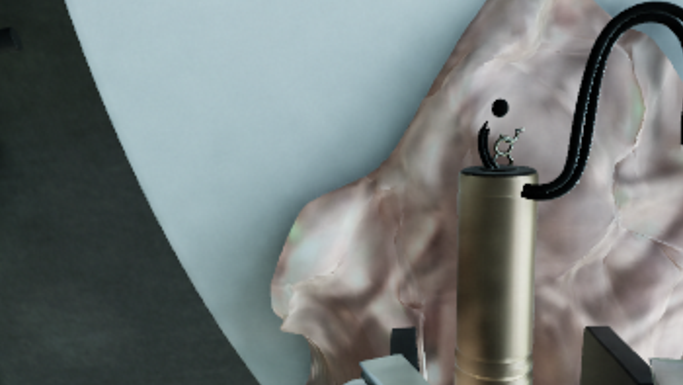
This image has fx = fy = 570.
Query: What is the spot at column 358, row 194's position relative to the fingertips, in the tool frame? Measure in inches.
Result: left 1.7; up 1.6; forward 1.8
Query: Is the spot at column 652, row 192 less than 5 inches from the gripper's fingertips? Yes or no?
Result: Yes.
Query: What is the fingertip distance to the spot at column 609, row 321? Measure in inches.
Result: 2.0
